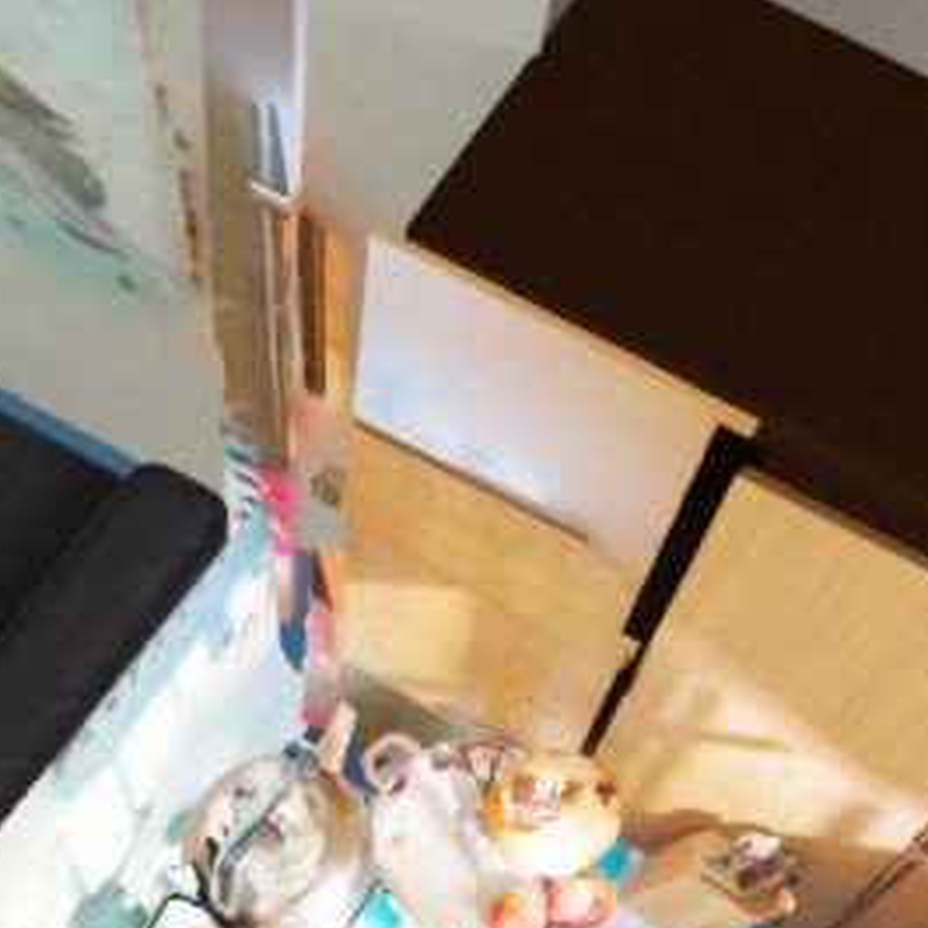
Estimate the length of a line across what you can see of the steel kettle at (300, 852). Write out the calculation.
True size ≈ 23.8 cm
Endpoints: (245, 762), (344, 924)
Size in pixels = sqrt((344 - 245)^2 + (924 - 762)^2) = 190 px
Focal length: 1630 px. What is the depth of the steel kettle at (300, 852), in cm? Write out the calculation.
Depth = focal length * true size / size in pixels = 1630 * 23.8 / 190 = 204.2 cm
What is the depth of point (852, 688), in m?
1.549
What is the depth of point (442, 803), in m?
2.064
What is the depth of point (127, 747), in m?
1.989
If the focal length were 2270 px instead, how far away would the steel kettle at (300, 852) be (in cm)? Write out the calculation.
Depth = focal length * true size / size in pixels = 2270 * 23.8 / 190 = 284.3 cm
